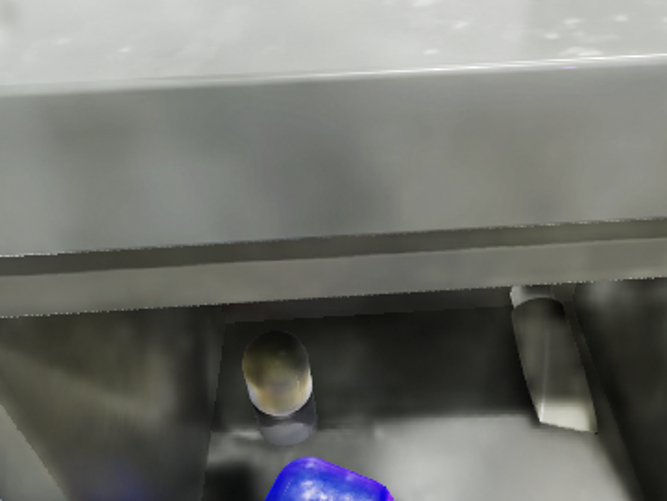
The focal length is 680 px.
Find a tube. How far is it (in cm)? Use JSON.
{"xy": [560, 402], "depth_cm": 38.1}
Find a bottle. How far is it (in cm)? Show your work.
Pixel: (287, 376)
Opposite edges: (249, 393), (312, 384)
Size in the image = √((312 - 249)² + (393 - 384)²) = 64 px
Physical size ≈ 3.3 cm
Distance from the camera = focal length · physical size / size in the image = 680 · 3.3 / 64 = 35.1 cm
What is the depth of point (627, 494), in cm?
35.9
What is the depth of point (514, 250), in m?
0.143
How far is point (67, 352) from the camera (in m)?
0.207
